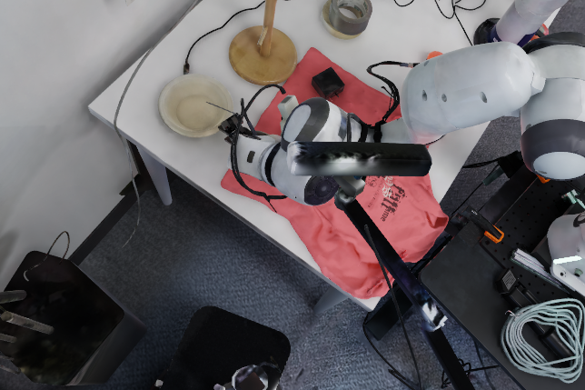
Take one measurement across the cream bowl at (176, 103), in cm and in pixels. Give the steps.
True span: about 15.9 cm
Edge pixels: (158, 105), (233, 105)
Apparent span = 233 - 158 = 75 px
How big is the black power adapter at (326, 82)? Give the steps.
True span: about 6.5 cm
Edge pixels: (319, 72), (335, 95)
Apparent span = sqrt((335 - 319)^2 + (95 - 72)^2) = 28 px
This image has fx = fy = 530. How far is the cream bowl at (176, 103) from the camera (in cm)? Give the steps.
Distance from the camera = focal length * true span / apparent span = 530 * 15.9 / 75 = 112.4 cm
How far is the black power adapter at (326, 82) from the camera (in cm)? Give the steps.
Distance from the camera = focal length * true span / apparent span = 530 * 6.5 / 28 = 123.0 cm
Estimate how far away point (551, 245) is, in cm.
113.7
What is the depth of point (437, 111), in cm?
72.6
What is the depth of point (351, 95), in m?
1.291
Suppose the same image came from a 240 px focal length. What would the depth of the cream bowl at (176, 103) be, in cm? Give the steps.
Distance from the camera = focal length * true span / apparent span = 240 * 15.9 / 75 = 50.9 cm
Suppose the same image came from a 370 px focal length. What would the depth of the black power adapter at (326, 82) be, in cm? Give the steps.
Distance from the camera = focal length * true span / apparent span = 370 * 6.5 / 28 = 85.9 cm
